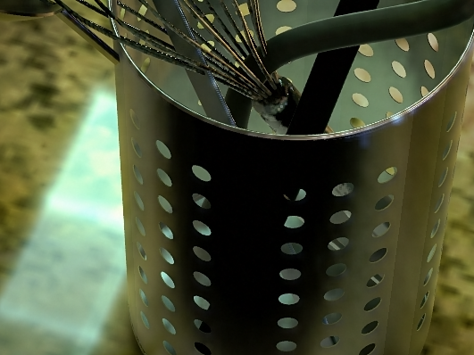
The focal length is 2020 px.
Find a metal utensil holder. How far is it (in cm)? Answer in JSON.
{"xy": [181, 153], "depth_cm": 64.9}
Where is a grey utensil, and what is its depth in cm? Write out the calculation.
Location: (364, 23)
Edges: (385, 7), (394, 40)
Apparent size = sqrt((394 - 385)^2 + (40 - 7)^2) = 34 px
Actual size ≈ 1.1 cm
Depth = focal length * actual size / apparent size = 2020 * 1.1 / 34 = 65.4 cm
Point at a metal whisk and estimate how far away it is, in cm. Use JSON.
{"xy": [278, 92], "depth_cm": 71.9}
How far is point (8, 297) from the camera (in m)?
0.799
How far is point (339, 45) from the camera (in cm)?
68.0
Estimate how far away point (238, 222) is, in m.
0.663
